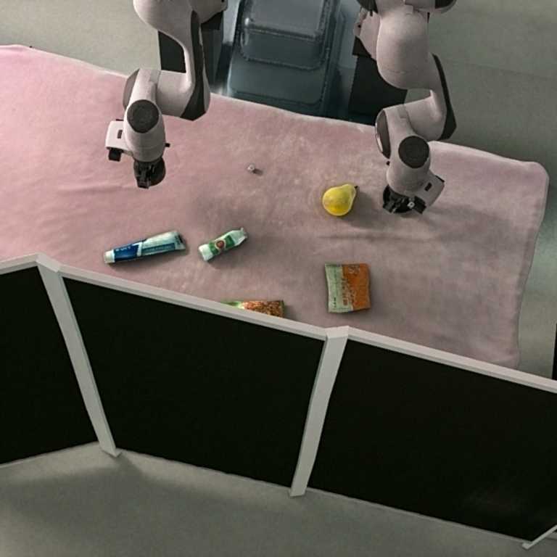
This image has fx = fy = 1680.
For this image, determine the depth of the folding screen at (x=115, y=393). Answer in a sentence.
The range from the camera to the folding screen at (x=115, y=393) is 3.79 m.

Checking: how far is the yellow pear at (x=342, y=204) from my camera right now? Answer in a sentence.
From where the picture was taken, the yellow pear at (x=342, y=204) is about 3.96 m away.

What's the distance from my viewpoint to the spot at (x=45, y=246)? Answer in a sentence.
The distance from the camera to the spot at (x=45, y=246) is 3.97 m.

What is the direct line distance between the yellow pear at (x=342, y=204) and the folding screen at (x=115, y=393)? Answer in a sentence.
A string stretched from the yellow pear at (x=342, y=204) to the folding screen at (x=115, y=393) would measure 0.69 m.

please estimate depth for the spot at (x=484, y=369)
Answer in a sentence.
In this image, the depth of the spot at (x=484, y=369) is roughly 2.87 m.

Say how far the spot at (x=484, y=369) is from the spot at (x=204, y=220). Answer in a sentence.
The 3D distance between the spot at (x=484, y=369) and the spot at (x=204, y=220) comes to 1.28 m.

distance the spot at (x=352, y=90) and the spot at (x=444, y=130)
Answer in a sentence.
In the real scene, the spot at (x=352, y=90) and the spot at (x=444, y=130) are separated by 0.61 m, point to point.

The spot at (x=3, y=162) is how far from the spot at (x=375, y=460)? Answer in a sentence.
The distance separating the spot at (x=375, y=460) and the spot at (x=3, y=162) is roughly 1.13 m.

